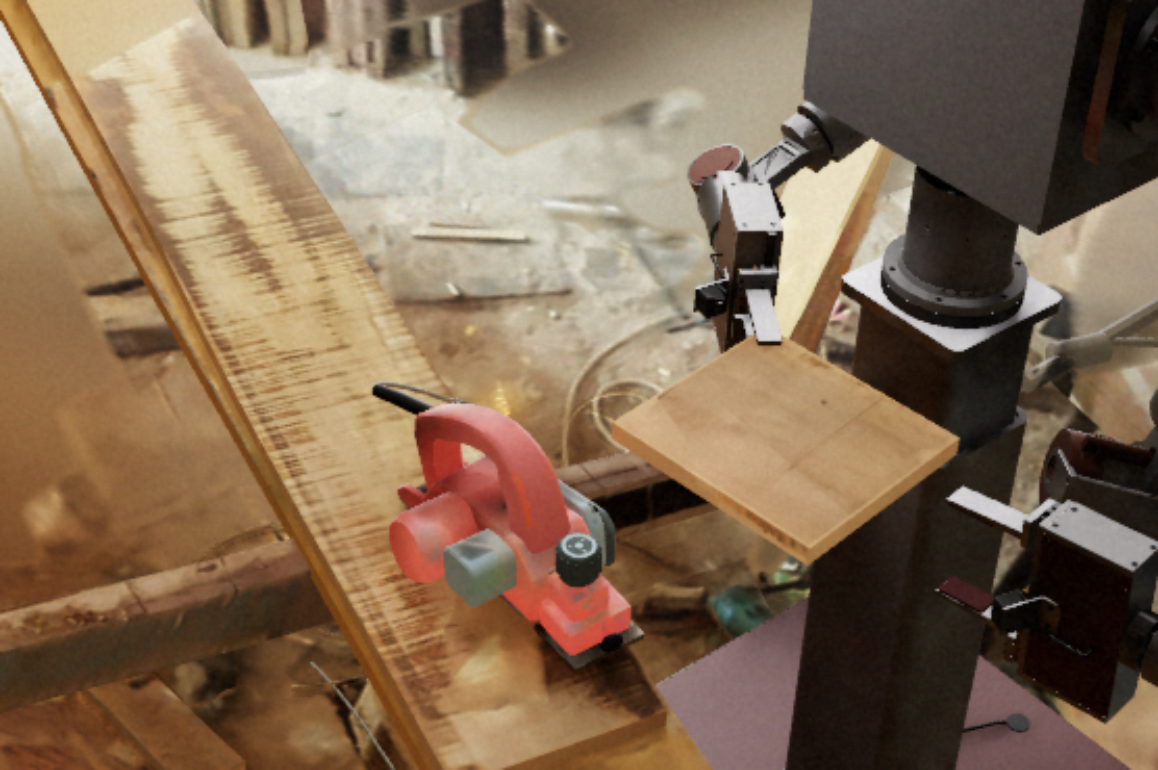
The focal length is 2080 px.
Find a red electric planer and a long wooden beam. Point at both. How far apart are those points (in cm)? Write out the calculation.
Red electric planer: at (486, 548), depth ~ 173.7 cm
Long wooden beam: at (42, 646), depth ~ 175.4 cm
Difference in the image plane ~ 38.6 cm
Depth difference = 175.4 - 173.7 = 1.7 cm
Total distance = sqrt(difference in the image plane**2 + depth difference**2) = sqrt(38.6**2 + 1.7**2) = 38.6 cm
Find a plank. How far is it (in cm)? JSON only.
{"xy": [178, 323], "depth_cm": 212.5}
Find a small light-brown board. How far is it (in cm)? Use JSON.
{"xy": [842, 433], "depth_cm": 177.3}
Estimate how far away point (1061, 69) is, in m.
1.634
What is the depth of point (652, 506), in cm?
202.5
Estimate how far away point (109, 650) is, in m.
1.794
